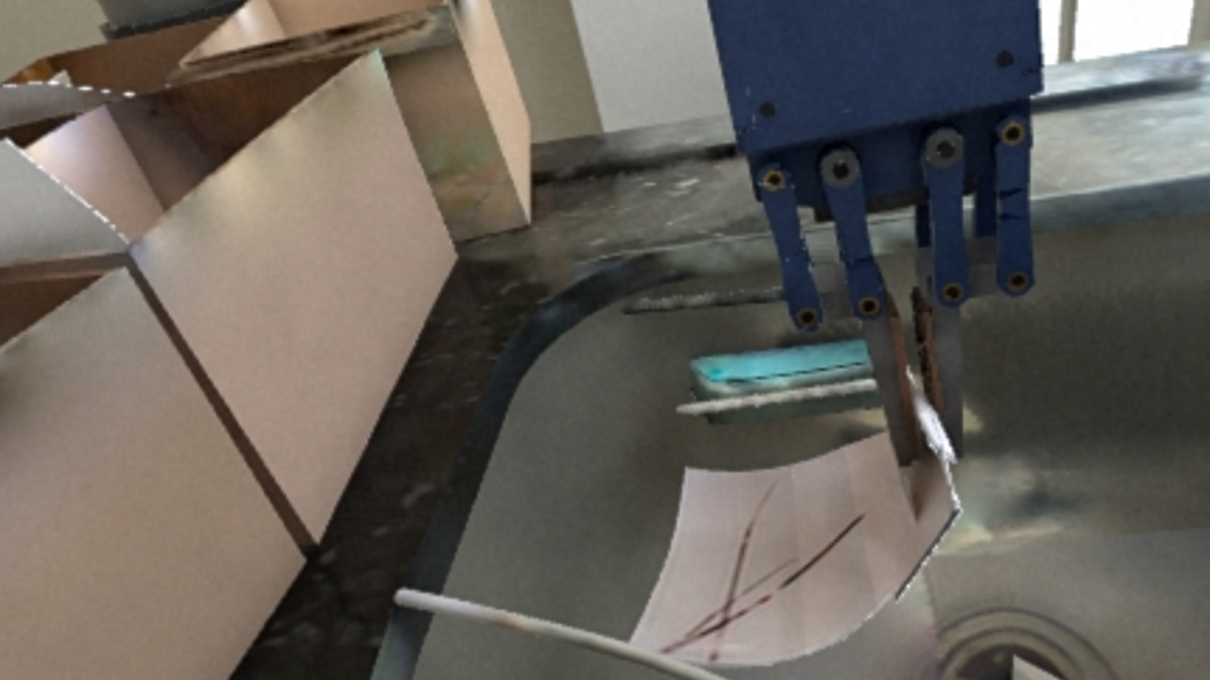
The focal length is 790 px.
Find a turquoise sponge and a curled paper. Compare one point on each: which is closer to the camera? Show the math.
Turquoise sponge: at (857, 369), depth ≈ 38.4 cm
Curled paper: at (776, 571), depth ≈ 26.6 cm
Depths: 26.6 < 38.4
Closer to the camera: curled paper
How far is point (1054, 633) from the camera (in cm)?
38.1
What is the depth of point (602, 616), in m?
0.401
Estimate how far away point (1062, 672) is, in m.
0.365
